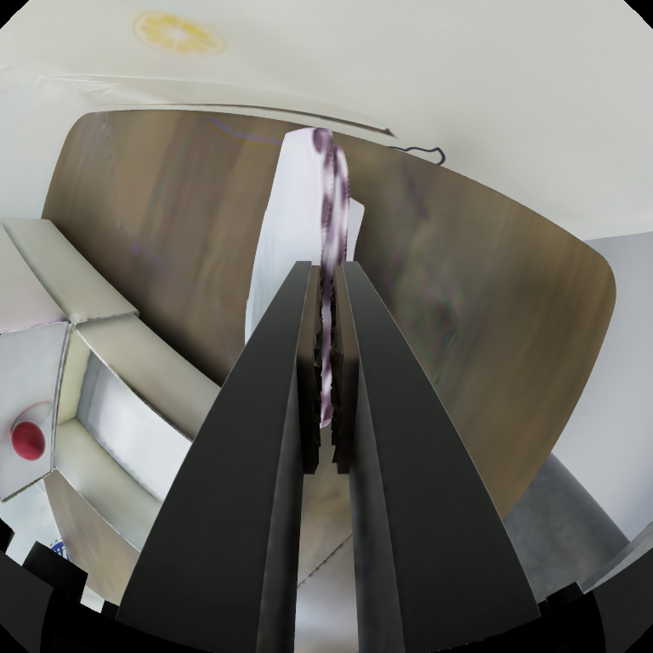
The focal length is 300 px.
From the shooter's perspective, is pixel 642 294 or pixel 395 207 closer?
pixel 395 207

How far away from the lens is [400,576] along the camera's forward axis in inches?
0.52

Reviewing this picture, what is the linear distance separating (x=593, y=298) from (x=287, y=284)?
250 millimetres

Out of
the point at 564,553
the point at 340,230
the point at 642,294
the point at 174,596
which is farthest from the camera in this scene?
the point at 642,294

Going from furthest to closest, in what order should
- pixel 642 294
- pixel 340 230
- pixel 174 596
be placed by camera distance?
pixel 642 294
pixel 340 230
pixel 174 596

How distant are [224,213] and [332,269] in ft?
0.478

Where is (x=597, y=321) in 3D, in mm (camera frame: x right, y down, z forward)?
(220, -4, 178)

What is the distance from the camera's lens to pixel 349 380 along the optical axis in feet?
0.125

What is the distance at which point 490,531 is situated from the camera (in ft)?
0.050

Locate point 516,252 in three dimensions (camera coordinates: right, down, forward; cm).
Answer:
(13.5, -5.3, 18.3)

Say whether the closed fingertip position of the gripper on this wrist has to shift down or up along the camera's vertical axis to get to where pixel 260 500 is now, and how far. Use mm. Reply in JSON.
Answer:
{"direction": "down", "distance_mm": 17}

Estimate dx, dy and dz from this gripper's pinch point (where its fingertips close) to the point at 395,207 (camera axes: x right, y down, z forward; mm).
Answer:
(47, -76, 108)

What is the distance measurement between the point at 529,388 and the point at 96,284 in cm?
36.3

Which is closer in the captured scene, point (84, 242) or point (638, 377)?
point (84, 242)

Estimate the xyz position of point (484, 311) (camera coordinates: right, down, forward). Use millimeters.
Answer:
(110, -10, 193)

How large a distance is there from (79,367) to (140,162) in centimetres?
20.6

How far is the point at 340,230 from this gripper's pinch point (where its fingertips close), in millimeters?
36

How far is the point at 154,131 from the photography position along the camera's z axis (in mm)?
206

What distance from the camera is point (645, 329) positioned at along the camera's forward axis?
77.6 cm

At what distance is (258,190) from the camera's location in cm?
20.2

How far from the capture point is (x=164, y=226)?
0.216 metres

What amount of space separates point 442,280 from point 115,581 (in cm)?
74.4

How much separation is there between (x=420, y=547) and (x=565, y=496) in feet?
1.359

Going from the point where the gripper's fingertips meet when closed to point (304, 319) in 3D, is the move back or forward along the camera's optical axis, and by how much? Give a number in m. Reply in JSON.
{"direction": "back", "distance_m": 0.036}

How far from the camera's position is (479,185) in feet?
0.590

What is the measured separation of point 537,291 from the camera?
184mm

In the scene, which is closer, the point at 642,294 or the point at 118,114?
the point at 118,114
